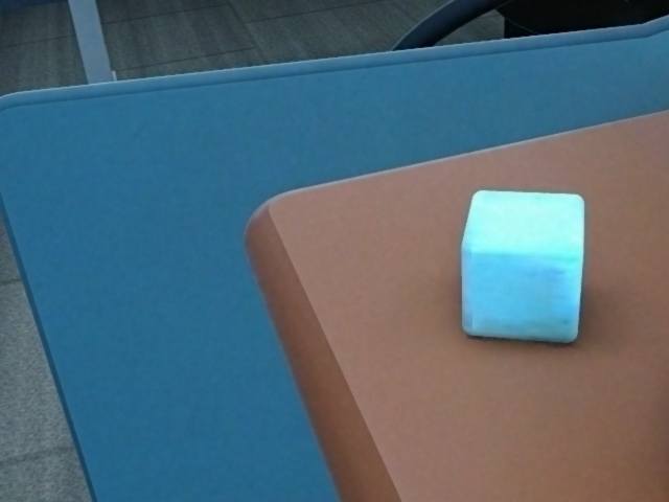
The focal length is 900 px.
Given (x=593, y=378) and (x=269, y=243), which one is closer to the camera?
(x=593, y=378)

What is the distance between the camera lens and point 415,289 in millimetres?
220

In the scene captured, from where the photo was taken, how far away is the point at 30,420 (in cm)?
134.9

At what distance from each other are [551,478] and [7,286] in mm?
1645

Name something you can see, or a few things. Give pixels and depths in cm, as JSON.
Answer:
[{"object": "light blue cube", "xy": [533, 301], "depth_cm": 19.2}]

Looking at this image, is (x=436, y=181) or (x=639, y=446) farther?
(x=436, y=181)

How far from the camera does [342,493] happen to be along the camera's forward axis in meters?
0.18

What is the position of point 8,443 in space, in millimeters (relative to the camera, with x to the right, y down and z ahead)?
(-472, 280, 1310)

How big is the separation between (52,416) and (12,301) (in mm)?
357

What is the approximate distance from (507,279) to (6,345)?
1.46m

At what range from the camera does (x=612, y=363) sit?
190mm

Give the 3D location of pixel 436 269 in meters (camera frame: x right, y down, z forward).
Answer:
(0.026, 0.005, 0.227)

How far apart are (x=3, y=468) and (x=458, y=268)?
1.19 metres

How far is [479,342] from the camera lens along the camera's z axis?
0.20 meters

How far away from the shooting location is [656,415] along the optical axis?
176 millimetres

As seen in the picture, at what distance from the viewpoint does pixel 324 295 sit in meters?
0.22

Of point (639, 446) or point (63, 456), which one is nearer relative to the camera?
point (639, 446)

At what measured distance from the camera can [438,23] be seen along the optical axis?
2.340 ft
